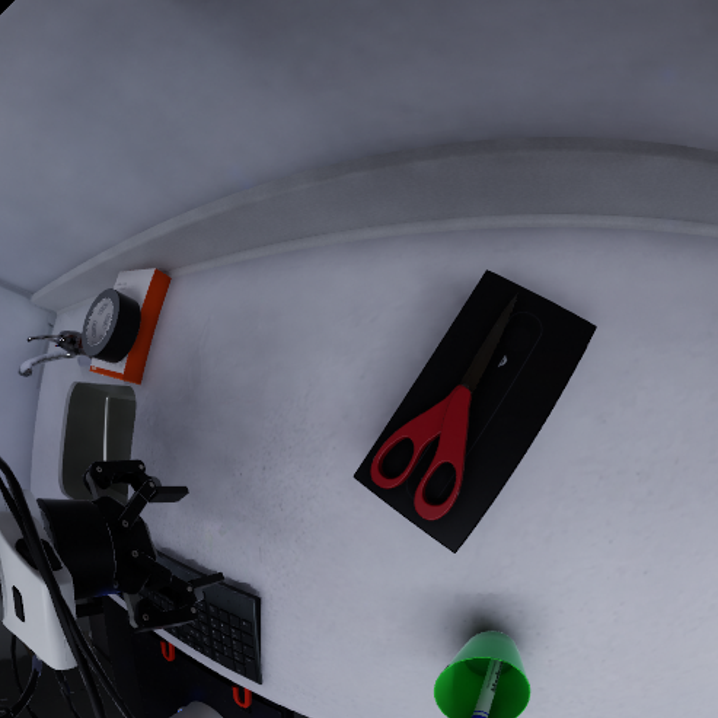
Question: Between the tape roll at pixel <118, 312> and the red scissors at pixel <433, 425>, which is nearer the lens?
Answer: the red scissors

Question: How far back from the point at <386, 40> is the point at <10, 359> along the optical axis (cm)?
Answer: 53.2 cm

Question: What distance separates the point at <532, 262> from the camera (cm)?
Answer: 34.7 cm

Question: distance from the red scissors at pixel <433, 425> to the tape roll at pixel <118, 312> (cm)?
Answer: 50.3 cm

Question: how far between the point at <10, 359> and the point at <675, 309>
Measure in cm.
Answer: 139.6 cm

